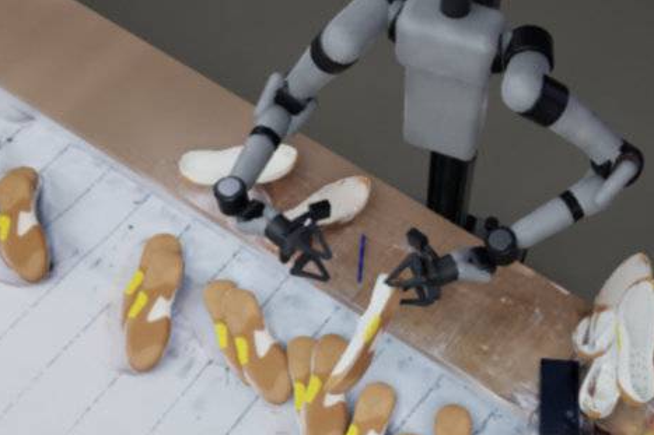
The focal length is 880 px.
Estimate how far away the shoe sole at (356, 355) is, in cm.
165.1
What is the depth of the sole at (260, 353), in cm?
190.9
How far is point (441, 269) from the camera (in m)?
1.727
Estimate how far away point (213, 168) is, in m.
2.038
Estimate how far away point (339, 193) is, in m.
2.036
